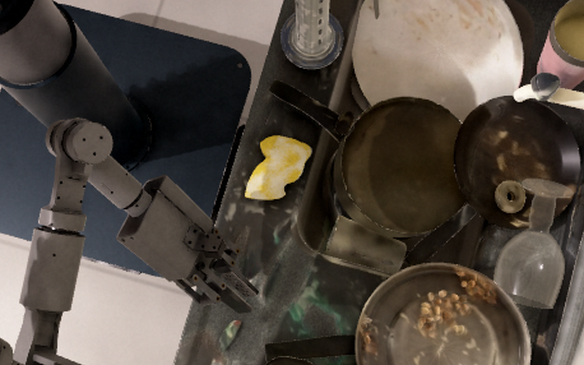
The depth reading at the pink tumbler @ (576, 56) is 1.16 m.
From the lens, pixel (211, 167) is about 1.87 m away.
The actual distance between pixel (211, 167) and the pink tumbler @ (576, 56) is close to 0.92 m.
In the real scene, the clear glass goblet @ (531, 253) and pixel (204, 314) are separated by 0.45 m, point to point.
